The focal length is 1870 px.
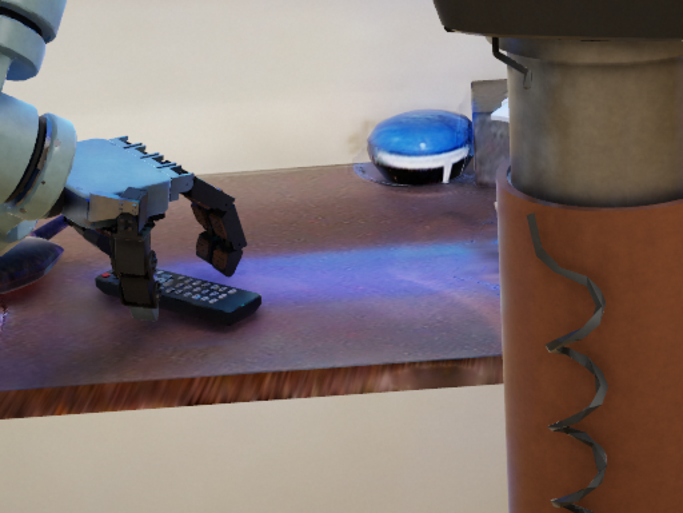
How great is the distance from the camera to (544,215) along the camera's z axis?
120.1cm

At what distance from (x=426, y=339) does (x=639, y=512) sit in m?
0.331

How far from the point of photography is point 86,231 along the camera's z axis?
64.23 inches

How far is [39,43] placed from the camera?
125.7cm

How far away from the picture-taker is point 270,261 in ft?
5.688

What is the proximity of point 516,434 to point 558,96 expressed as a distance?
0.824ft

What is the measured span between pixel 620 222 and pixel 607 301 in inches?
2.15

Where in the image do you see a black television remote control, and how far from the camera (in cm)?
(202, 295), 162.2 cm

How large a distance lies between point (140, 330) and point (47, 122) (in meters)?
0.379

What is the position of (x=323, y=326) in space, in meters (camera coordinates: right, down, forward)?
(-0.015, 0.059, 1.584)

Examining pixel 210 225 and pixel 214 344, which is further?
pixel 210 225

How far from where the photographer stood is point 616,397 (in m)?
1.227

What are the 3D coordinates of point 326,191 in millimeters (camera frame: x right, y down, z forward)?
(-16, -66, 1904)

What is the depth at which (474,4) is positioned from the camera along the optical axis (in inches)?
45.01

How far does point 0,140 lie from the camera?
4.023 feet

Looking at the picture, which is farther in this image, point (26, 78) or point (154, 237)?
point (154, 237)

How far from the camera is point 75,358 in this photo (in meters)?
1.556

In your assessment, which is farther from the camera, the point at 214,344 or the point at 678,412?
the point at 214,344
